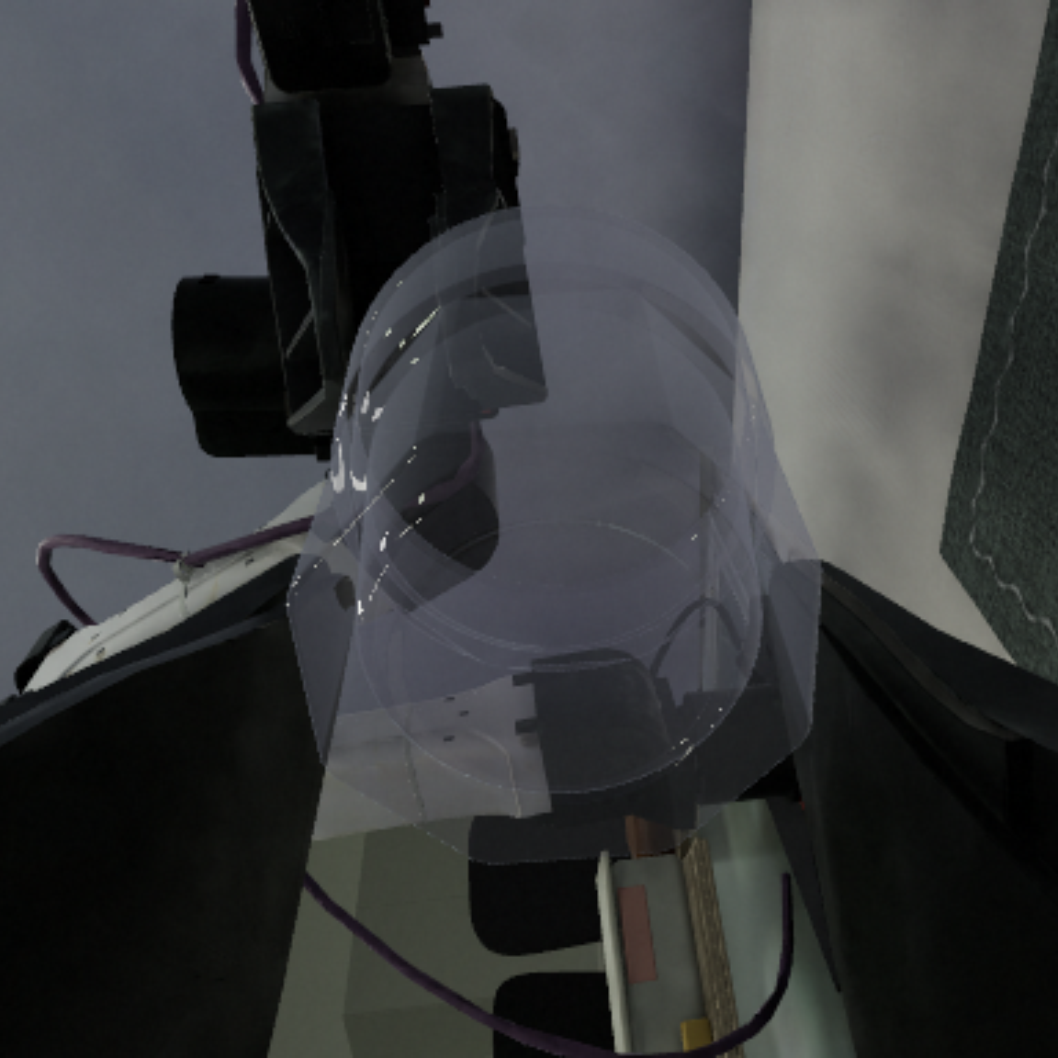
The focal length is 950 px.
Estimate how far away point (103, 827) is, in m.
0.077
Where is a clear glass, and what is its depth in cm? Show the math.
Location: (511, 538)
Edge pixels: (303, 549), (801, 514)
Span in the image = √((801 − 303)² + (549 − 514)²) = 499 px
True span ≈ 5.7 cm
Depth = focal length × true span ÷ span in the image = 950 × 5.7 ÷ 499 = 10.9 cm
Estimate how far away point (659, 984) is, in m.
0.903
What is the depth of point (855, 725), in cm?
11.1
